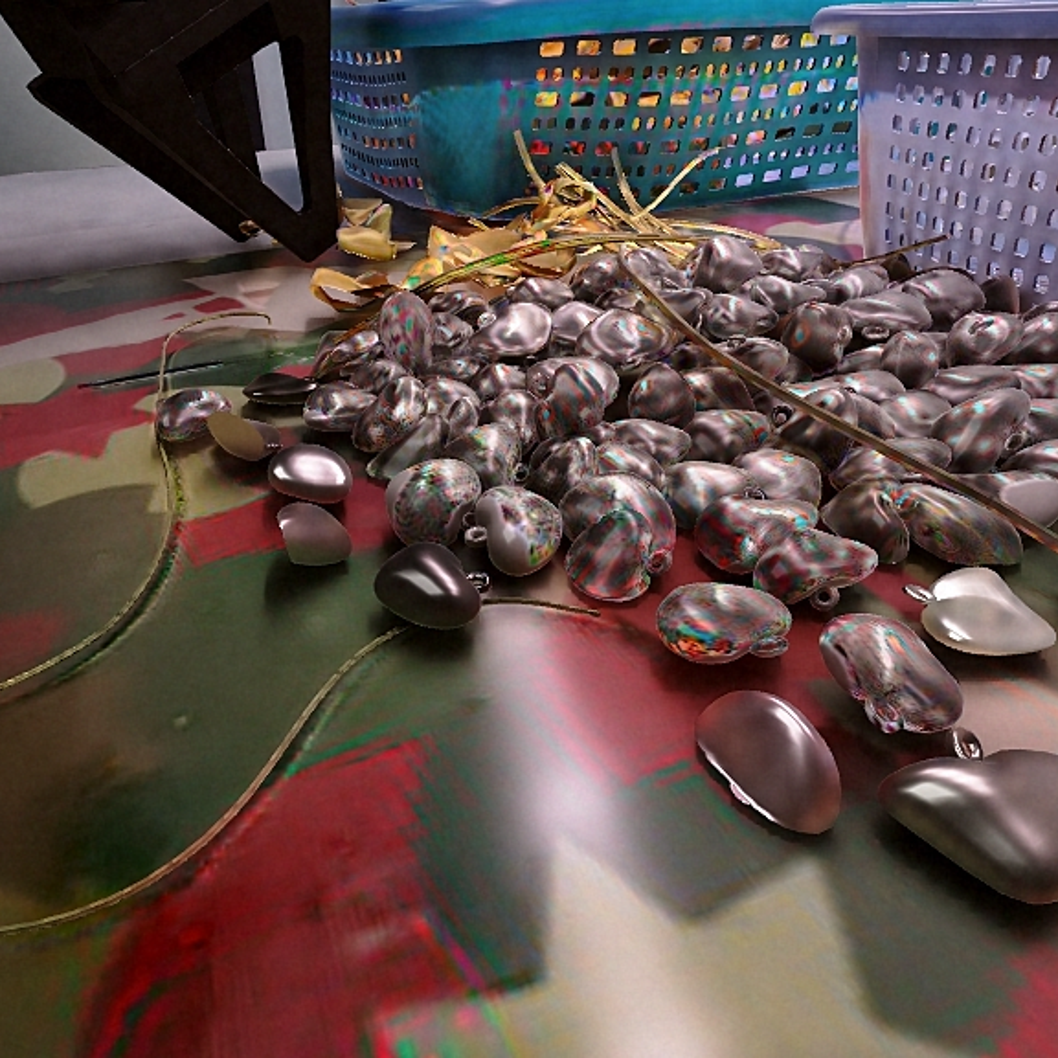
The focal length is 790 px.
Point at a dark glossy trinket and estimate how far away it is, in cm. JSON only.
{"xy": [414, 570], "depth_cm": 10.2}
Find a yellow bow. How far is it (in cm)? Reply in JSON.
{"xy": [381, 221], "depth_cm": 26.9}
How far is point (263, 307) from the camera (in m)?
0.227
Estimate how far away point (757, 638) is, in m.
0.094
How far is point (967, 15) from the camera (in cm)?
16.0
